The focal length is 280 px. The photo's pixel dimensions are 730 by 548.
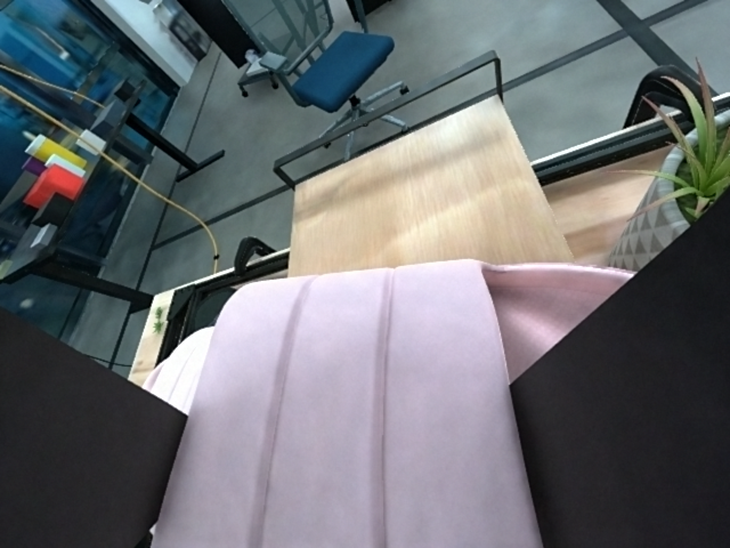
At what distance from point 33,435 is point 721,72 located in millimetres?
1882

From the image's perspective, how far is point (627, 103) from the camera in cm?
115.8

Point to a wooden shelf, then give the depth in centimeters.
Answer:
(408,182), 22.1 centimeters

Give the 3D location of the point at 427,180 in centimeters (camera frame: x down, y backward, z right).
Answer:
(-7.1, -21.3, 4.8)

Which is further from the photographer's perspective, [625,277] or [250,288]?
[250,288]

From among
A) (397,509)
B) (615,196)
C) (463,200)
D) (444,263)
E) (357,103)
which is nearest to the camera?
(397,509)

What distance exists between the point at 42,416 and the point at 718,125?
0.989 ft

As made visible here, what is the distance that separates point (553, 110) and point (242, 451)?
1.74m

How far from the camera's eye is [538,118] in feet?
4.33

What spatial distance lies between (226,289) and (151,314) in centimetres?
31.1

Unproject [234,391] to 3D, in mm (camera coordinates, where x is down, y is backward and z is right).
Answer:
(28, -66, -31)

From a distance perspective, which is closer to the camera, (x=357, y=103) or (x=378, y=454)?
(x=378, y=454)

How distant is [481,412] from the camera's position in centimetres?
4.9

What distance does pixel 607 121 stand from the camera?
45.89 inches

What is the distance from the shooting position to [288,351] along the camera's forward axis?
7.0 cm

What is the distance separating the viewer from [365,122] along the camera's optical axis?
225mm

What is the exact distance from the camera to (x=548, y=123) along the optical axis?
1286mm

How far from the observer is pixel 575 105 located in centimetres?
126.1
